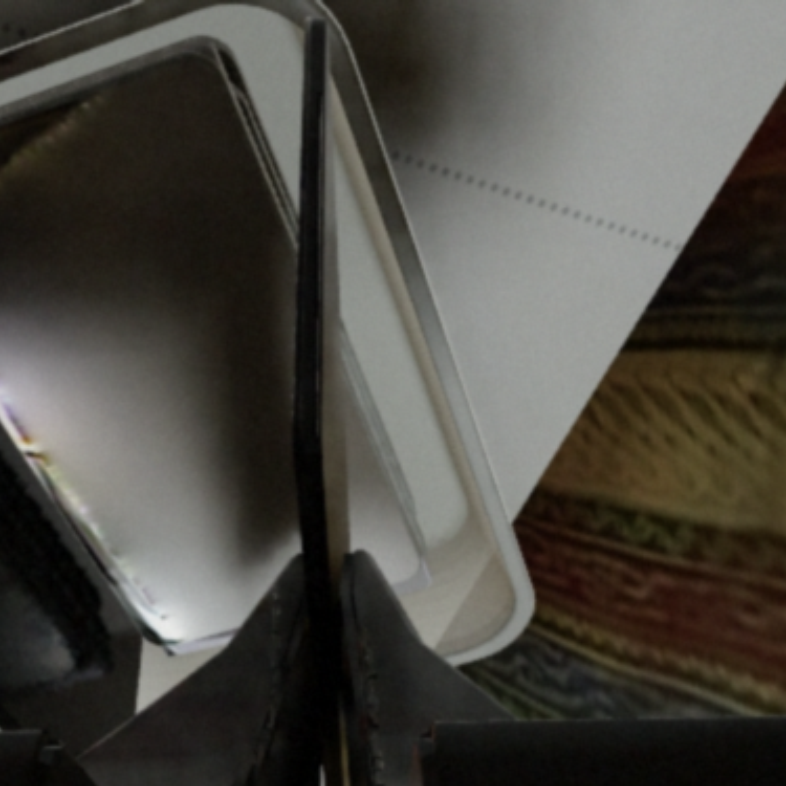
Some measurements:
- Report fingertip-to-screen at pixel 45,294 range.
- 12.3 cm.
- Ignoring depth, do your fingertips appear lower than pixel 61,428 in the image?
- Yes.
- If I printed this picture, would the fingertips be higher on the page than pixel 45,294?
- No.
